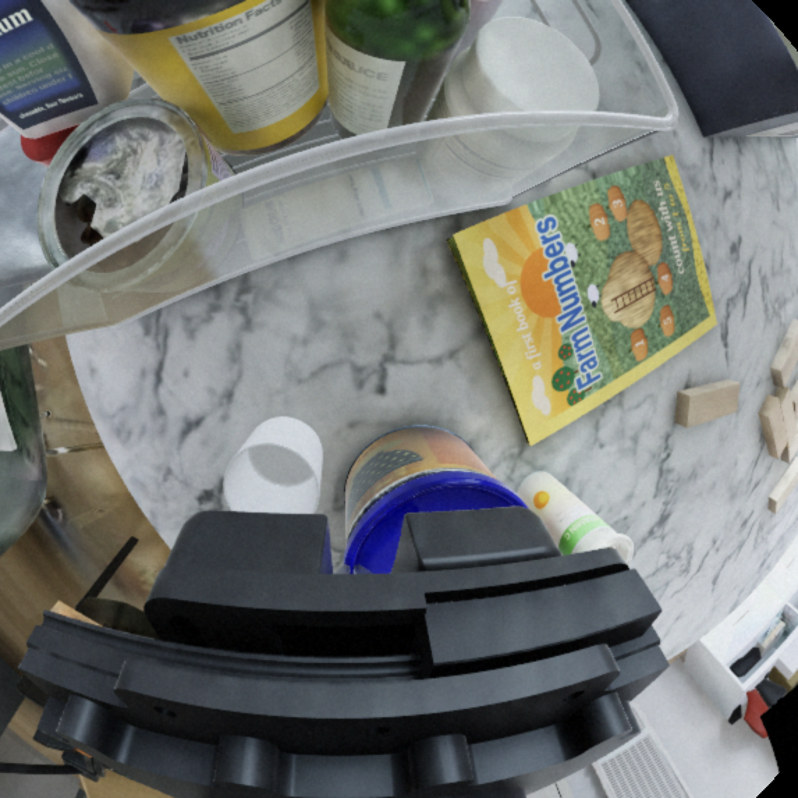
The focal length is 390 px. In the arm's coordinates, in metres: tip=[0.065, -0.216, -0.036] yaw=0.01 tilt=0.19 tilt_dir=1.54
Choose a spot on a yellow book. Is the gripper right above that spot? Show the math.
Yellow book: at (578, 291)
Where the gripper would land: (349, 550)
Error right in the picture ≈ 0.130 m
Error up in the picture ≈ 0.121 m
Picture right, in the arm's axes = (cos(yaw), sin(yaw)) = (cos(0.01), sin(0.01)) = (1.000, 0.010)
Picture up, in the arm's axes = (-sin(yaw), cos(yaw)) = (-0.010, 1.000)
Move = error right × picture right + error up × picture up = 0.130 × (1.000, 0.010) + 0.121 × (-0.010, 1.000) = (0.129, 0.122) m
New position = tip + move = (0.065, -0.216) + (0.129, 0.122) = (0.194, -0.094) m
Length of the move = √(0.129² + 0.122²) = 0.178 m
Lined up (within 0.02 m)? 0.178 ≥ 0.02, so no
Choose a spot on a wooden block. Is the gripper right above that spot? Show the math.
Wooden block: at (783, 371)
Where the gripper would land: (349, 550)
Error right in the picture ≈ 0.409 m
Error up in the picture ≈ 0.086 m
Picture right, in the arm's axes = (cos(yaw), sin(yaw)) = (cos(0.01), sin(0.01)) = (1.000, 0.010)
Picture up, in the arm's axes = (-sin(yaw), cos(yaw)) = (-0.010, 1.000)
Move = error right × picture right + error up × picture up = 0.409 × (1.000, 0.010) + 0.086 × (-0.010, 1.000) = (0.408, 0.090) m
New position = tip + move = (0.065, -0.216) + (0.408, 0.090) = (0.473, -0.126) m
Length of the move = √(0.408² + 0.090²) = 0.418 m
Lined up (within 0.02 m)? 0.418 ≥ 0.02, so no
